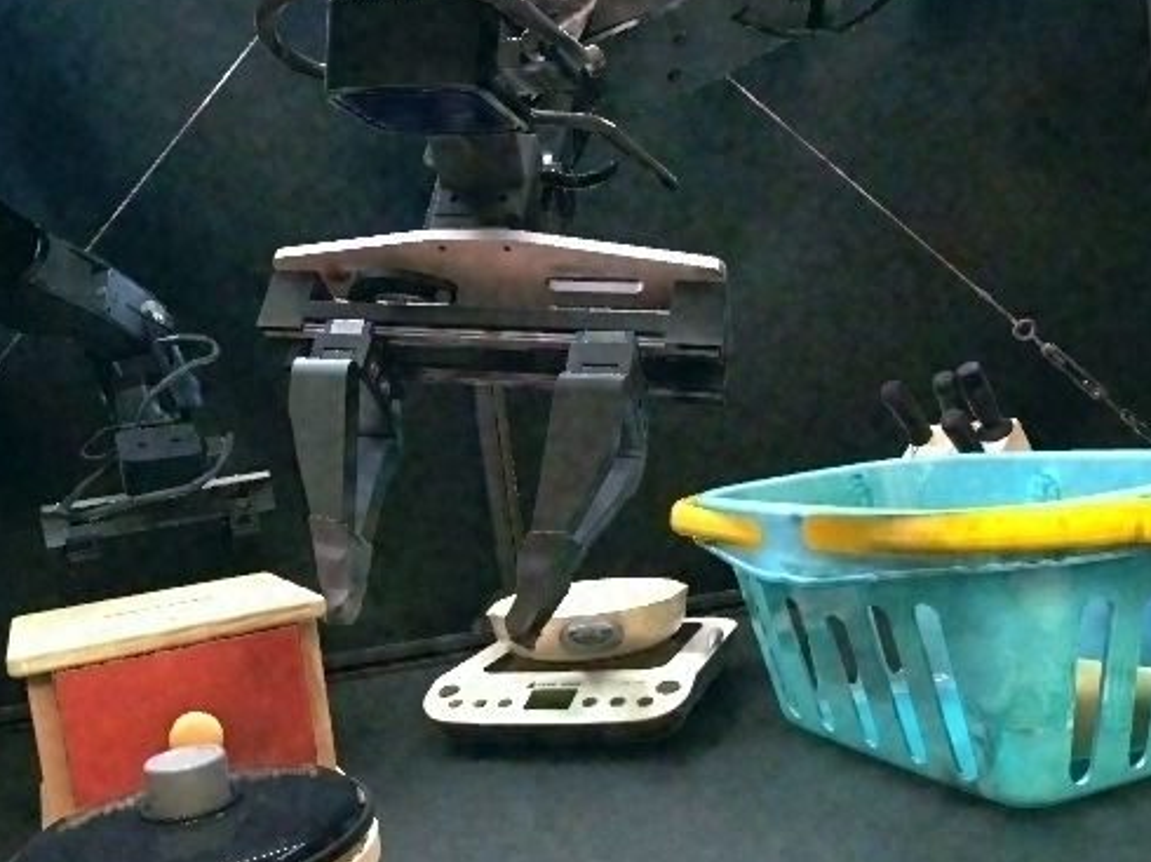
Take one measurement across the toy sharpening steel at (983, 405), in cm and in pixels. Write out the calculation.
Real span ≈ 5.8 cm
Opposite edges: (963, 365), (1000, 440)
Apparent span = sqrt((1000 - 963)^2 + (440 - 365)^2) = 84 px
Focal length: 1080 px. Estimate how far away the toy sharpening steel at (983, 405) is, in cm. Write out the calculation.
Distance = focal length * real span / apparent span = 1080 * 5.8 / 84 = 74.6 cm
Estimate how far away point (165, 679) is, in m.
0.512
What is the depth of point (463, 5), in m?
0.264
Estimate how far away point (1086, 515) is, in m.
0.378
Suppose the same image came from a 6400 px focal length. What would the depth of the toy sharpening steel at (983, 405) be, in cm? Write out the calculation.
Distance = focal length * real span / apparent span = 6400 * 5.8 / 84 = 441.9 cm
